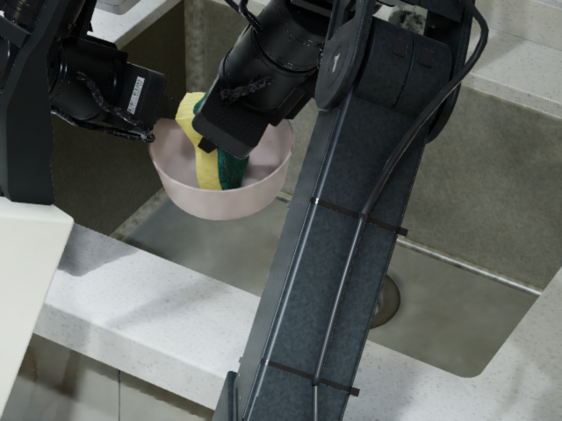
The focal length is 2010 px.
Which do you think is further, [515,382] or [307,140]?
[307,140]

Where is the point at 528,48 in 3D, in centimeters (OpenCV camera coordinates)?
(23.8, -15.6, 193.4)

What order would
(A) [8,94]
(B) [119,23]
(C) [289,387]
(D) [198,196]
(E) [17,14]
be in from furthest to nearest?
(B) [119,23] → (D) [198,196] → (E) [17,14] → (A) [8,94] → (C) [289,387]

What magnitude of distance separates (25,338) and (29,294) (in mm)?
35

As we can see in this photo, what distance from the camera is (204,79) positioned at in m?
2.055

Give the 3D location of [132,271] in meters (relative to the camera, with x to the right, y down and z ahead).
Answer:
(-0.121, 0.049, 1.626)

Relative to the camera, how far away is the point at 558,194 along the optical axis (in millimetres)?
1905

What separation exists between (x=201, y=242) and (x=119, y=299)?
40.9 centimetres

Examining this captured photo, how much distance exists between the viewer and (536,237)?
6.354 feet

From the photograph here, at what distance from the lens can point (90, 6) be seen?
5.001ft

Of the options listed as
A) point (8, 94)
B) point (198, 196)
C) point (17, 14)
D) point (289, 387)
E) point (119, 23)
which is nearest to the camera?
point (289, 387)

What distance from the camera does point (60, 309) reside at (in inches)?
62.43

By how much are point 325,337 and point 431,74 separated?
17.0cm

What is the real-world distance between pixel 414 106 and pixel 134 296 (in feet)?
1.535

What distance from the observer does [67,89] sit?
151.4 cm

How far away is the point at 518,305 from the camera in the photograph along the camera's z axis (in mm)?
1946

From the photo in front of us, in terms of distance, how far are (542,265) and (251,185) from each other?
18.73 inches

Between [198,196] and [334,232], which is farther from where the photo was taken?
[198,196]

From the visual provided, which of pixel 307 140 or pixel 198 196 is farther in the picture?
pixel 307 140

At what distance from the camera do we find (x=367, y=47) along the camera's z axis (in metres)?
1.195

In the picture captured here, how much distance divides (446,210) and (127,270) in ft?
1.491

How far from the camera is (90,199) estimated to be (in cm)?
194.1

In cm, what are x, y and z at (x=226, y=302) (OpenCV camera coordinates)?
(-4.3, 7.3, 160.1)
